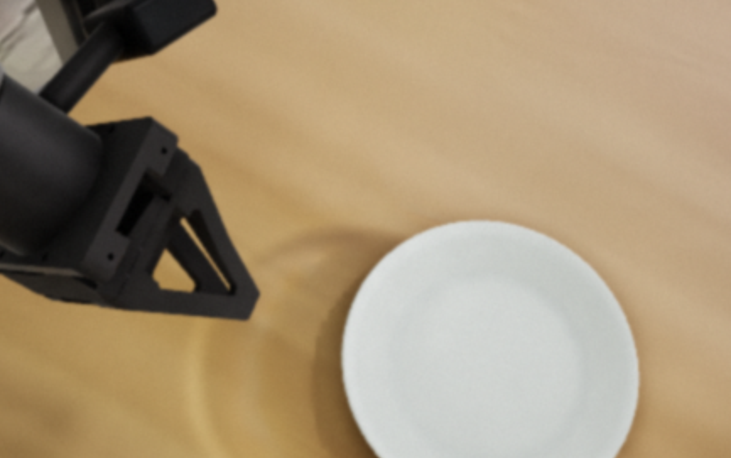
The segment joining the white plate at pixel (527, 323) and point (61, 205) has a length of 26.5cm.
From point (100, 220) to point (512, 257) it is 25.6cm.
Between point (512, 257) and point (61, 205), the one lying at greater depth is point (512, 257).
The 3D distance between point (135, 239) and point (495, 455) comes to 22.6cm.
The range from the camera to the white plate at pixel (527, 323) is 54.4cm.
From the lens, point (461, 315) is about 54.4cm away.
